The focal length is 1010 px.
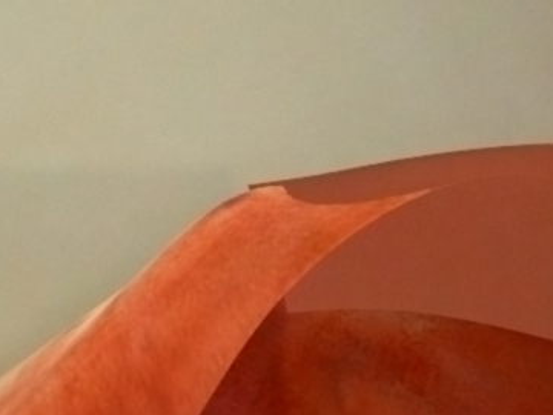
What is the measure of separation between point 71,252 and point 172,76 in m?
0.072

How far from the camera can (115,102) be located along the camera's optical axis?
317 millimetres

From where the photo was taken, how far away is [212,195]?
0.301m

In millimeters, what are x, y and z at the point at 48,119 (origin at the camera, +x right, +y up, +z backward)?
(-72, 28, -311)

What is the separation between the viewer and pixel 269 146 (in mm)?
313

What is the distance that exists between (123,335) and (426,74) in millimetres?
169

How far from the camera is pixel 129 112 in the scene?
31.5 centimetres

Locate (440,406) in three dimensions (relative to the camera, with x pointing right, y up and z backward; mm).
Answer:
(39, -49, -259)

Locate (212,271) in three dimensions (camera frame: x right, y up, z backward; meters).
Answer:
(-0.013, -0.013, -0.201)

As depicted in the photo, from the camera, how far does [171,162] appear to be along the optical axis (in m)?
0.307

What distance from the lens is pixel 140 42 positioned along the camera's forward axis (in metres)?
0.332

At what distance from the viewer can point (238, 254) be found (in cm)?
20.0

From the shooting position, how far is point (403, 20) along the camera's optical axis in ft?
1.137

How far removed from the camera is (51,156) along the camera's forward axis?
304 millimetres
